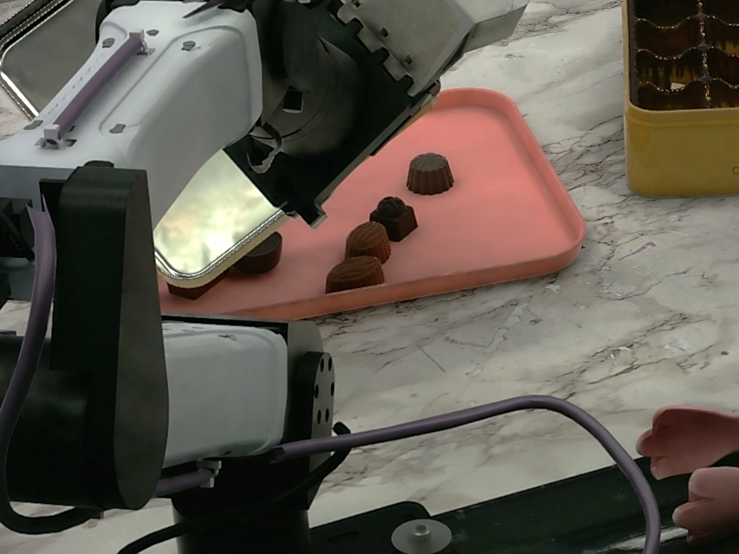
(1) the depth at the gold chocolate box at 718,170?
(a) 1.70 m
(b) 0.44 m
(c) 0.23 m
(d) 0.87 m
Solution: (a)
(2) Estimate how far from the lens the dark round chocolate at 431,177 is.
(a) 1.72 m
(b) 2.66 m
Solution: (a)
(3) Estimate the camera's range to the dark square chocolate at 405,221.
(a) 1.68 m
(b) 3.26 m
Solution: (a)
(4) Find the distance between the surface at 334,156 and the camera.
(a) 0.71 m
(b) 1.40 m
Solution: (b)
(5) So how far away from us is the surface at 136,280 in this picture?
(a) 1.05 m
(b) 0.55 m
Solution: (a)
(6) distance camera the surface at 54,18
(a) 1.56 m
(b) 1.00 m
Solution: (a)
